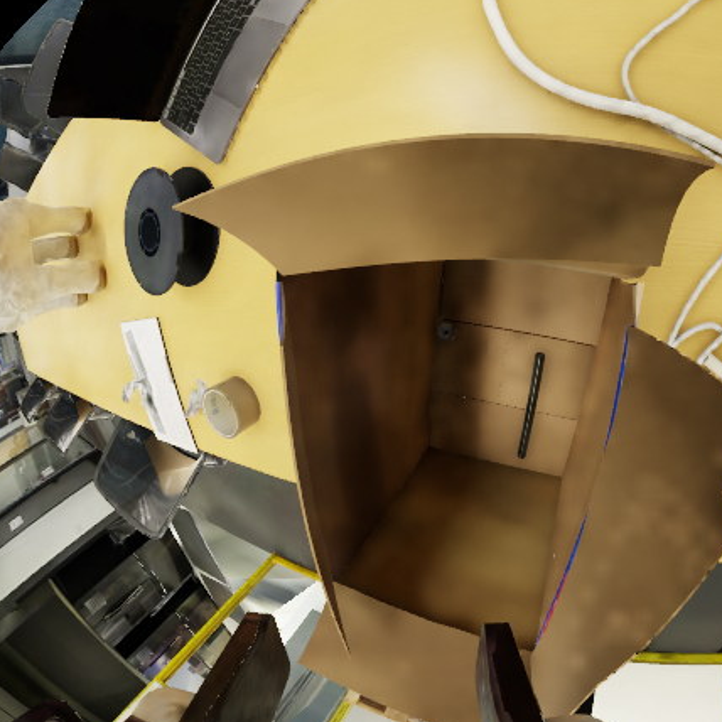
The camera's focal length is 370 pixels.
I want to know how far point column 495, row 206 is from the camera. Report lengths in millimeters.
Depth: 92 mm.
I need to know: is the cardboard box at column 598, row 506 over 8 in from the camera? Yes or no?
No.
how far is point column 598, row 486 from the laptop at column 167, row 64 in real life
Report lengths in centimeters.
Approximately 74.4 cm.
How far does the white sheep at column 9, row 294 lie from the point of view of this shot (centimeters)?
Close to 47.4 cm.
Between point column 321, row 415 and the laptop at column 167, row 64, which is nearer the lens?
Point column 321, row 415 is closest.
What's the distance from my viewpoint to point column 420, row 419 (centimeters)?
I'd say 40.0 cm.
